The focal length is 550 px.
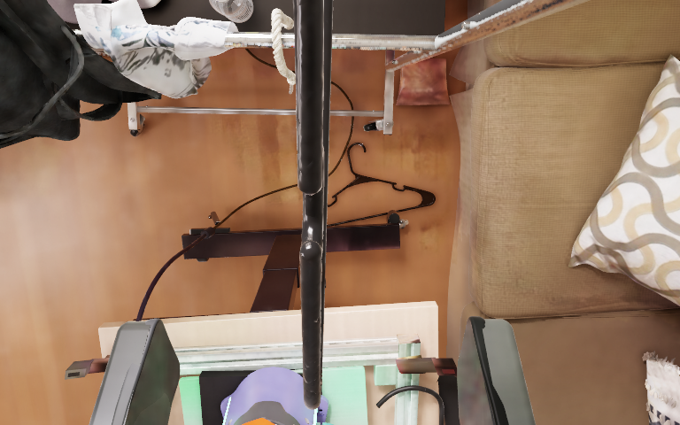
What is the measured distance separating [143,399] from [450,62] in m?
1.61

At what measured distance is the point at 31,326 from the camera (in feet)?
5.82

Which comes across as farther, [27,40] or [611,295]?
[611,295]

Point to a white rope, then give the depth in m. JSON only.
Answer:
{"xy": [284, 21], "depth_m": 0.836}

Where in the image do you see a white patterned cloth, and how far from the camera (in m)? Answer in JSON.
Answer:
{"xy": [177, 73], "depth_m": 0.976}

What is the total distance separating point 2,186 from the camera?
1.67m

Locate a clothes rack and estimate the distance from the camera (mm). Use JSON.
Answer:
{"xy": [489, 23], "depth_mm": 488}

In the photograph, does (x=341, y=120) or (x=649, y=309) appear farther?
(x=341, y=120)

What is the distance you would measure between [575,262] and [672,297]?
192mm

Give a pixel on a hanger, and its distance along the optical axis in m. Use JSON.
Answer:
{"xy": [426, 199], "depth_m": 1.684}

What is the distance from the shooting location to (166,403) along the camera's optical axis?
0.361ft

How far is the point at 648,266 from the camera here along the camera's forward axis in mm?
1114

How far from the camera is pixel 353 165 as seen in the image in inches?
65.53

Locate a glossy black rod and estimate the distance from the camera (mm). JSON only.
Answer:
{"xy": [314, 197], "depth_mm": 171}

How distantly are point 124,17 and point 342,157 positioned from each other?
89.3 centimetres

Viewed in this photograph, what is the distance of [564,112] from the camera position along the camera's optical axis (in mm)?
1160

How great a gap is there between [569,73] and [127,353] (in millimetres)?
1220

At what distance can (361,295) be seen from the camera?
1.75 m

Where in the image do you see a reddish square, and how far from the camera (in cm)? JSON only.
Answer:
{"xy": [425, 80], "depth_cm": 156.7}

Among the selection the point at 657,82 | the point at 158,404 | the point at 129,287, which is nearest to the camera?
the point at 158,404

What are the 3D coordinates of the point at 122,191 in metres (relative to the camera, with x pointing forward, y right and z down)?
(1.678, -0.660, -0.063)

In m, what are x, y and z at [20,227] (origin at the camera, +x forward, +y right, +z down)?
(1.702, -0.982, 0.048)

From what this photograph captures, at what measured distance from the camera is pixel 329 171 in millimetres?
1668
